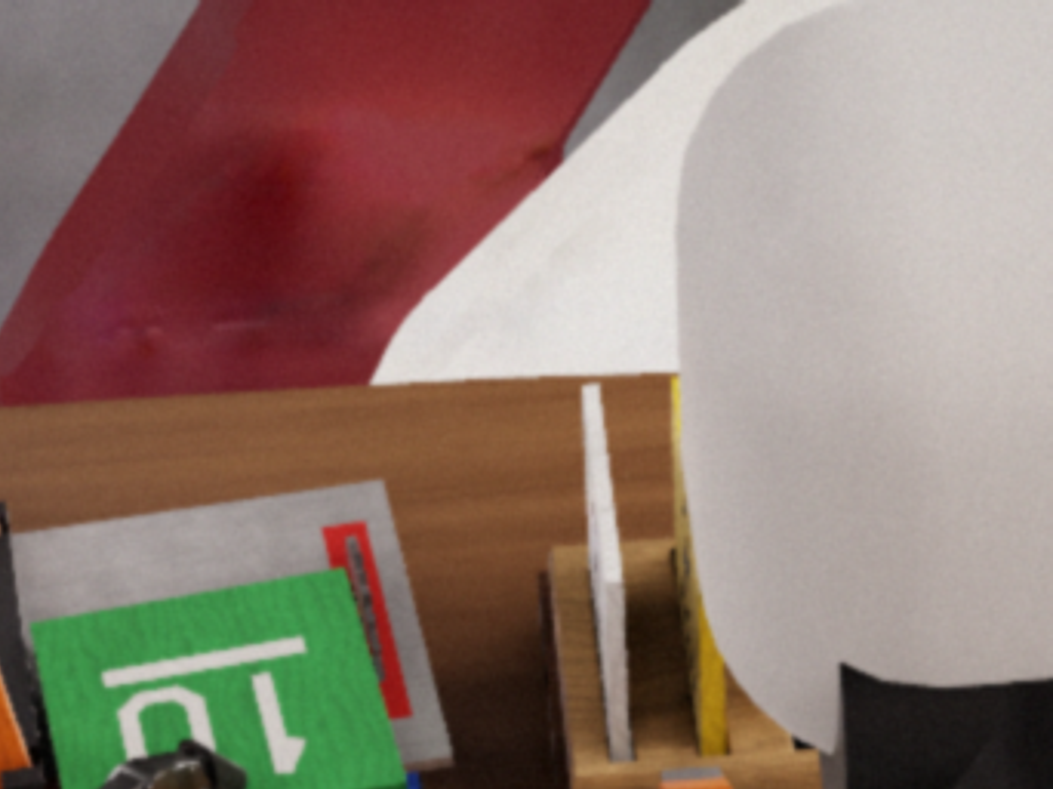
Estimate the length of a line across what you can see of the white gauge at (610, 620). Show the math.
Real size: about 13.7 cm
Edge pixels: (587, 385), (625, 760)
Apparent size = sqrt((625 - 587)^2 + (760 - 385)^2) = 377 px
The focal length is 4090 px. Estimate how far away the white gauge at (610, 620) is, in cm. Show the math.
Depth = focal length * real size / apparent size = 4090 * 13.7 / 377 = 148.6 cm
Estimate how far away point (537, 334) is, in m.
2.538
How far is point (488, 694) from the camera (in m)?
1.524
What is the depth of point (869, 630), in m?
0.815
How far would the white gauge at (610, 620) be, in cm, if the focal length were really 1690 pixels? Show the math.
Depth = focal length * real size / apparent size = 1690 * 13.7 / 377 = 61.4 cm
